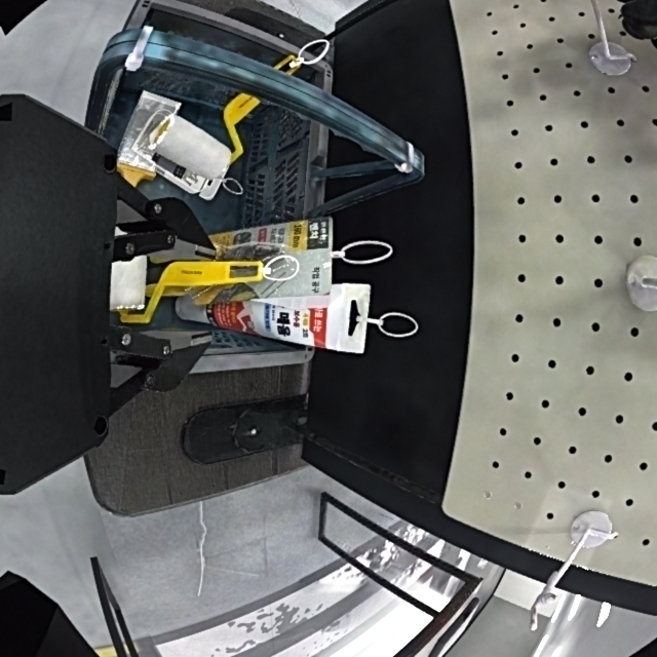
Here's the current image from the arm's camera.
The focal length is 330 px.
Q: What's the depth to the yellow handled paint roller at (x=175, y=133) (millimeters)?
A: 244 millimeters
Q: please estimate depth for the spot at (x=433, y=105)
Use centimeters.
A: 30.6 centimeters
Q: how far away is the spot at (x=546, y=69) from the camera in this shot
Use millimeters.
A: 158 millimeters
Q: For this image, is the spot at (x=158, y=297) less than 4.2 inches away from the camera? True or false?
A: false
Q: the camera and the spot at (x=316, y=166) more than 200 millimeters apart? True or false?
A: true
